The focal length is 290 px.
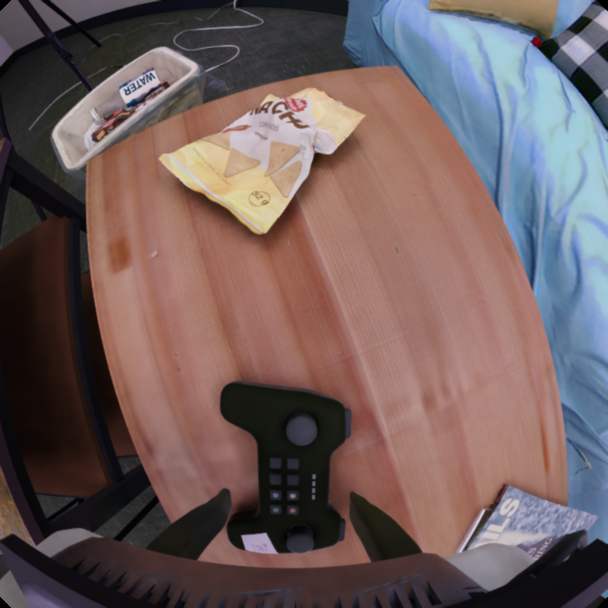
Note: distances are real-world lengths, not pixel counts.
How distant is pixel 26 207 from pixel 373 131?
136.1cm

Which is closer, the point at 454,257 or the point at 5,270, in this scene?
the point at 454,257

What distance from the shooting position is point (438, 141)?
0.923ft

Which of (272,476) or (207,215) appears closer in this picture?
(272,476)

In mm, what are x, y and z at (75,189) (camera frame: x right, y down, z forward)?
(-843, -422, 783)

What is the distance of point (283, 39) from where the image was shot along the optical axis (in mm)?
900

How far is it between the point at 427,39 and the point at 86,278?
3.177 feet

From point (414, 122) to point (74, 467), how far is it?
2.175 ft

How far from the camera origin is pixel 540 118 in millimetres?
317

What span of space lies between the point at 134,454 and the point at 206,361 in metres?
0.523

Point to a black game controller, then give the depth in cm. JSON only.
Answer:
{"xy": [299, 472], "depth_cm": 19.2}

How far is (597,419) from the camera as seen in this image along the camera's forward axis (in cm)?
31.8

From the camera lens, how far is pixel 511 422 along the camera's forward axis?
23.3 centimetres

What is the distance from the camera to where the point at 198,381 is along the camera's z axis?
0.240 m

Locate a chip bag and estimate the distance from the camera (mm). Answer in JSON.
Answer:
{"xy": [264, 176], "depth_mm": 249}

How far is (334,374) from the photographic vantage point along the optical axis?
0.242 m

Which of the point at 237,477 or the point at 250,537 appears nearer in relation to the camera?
the point at 250,537

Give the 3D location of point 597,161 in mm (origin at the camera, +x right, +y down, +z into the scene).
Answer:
(565, -275, 304)

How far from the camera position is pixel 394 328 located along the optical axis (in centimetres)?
24.8

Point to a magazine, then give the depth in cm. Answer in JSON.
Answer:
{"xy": [473, 528], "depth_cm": 20.9}
